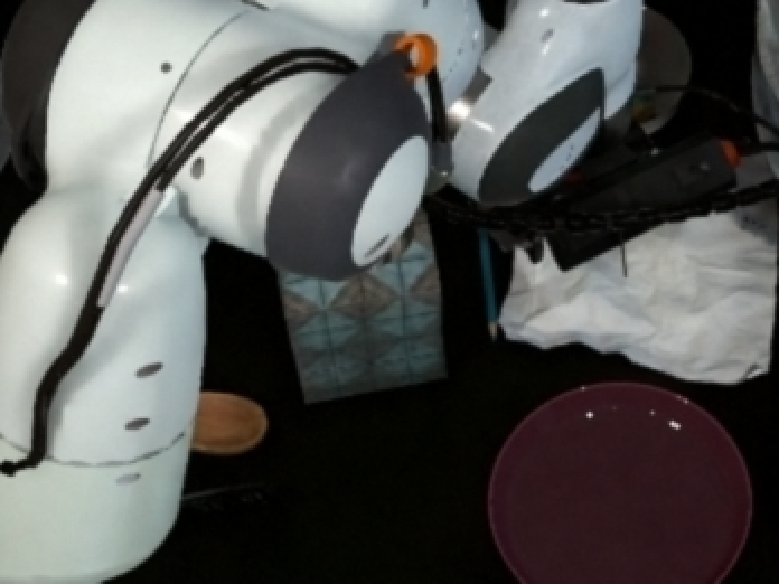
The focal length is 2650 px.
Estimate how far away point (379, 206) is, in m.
1.236
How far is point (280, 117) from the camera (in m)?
1.229
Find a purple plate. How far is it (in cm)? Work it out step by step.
Position in the image: (648, 520)
Endpoints: (490, 483), (749, 483)
Apparent size = 749 - 490 = 259 px
Physical size ≈ 18.5 cm
Distance = focal length × physical size / apparent size = 2650 × 18.5 / 259 = 189.3 cm
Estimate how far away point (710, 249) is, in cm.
202.5
